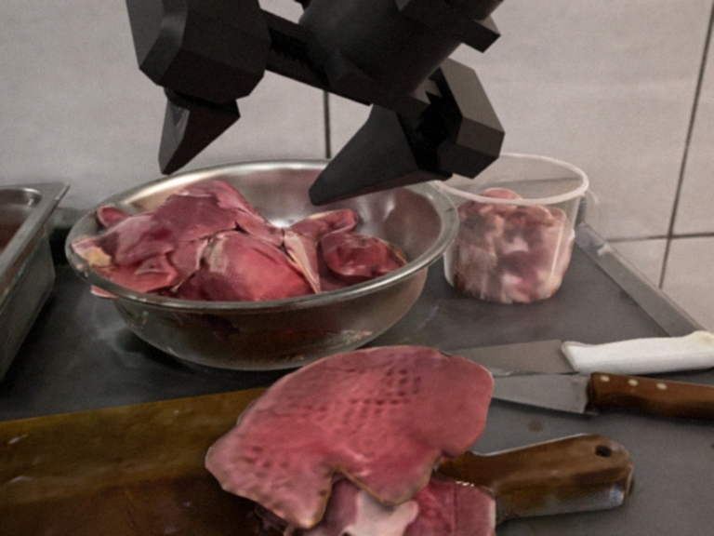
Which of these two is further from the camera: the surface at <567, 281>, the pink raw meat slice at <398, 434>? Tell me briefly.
My answer is the surface at <567, 281>.
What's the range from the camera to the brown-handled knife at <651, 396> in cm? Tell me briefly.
Its depth is about 49.8 cm.
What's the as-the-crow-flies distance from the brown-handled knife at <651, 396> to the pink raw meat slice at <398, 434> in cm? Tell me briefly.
roughly 21.7 cm
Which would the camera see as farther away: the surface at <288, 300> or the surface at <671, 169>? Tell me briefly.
The surface at <671, 169> is further.
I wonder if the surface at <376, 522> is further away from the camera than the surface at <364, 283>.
no
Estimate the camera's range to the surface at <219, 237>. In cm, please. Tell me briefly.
It's roughly 53.7 cm from the lens.
